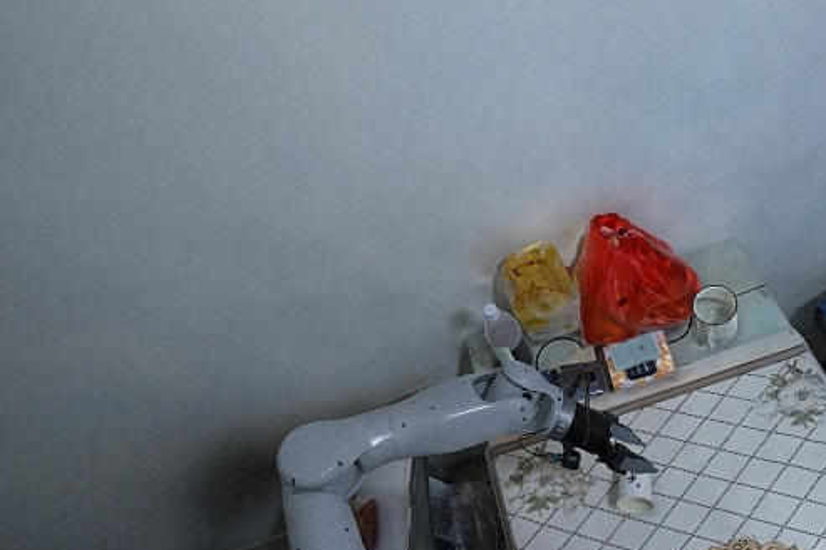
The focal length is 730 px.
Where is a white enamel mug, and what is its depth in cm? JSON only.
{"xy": [719, 317], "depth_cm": 161.3}
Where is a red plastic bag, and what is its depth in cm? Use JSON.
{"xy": [664, 289], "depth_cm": 153.3}
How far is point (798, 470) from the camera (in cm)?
137.5
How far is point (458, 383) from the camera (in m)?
1.145
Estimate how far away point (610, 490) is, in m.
1.447
